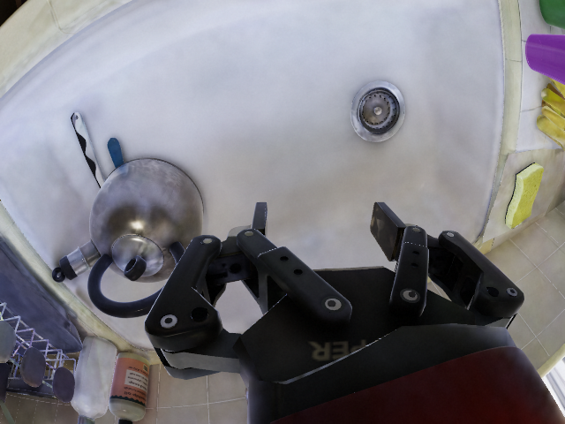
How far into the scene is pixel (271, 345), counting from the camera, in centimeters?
~6.7 centimeters
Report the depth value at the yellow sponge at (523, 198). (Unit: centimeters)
~33.1 centimeters
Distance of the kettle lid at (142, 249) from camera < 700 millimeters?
yes
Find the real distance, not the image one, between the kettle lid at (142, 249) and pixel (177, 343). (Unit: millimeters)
~290 millimeters
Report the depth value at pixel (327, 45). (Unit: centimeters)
~35.4 centimeters
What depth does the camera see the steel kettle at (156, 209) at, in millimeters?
~321 millimeters
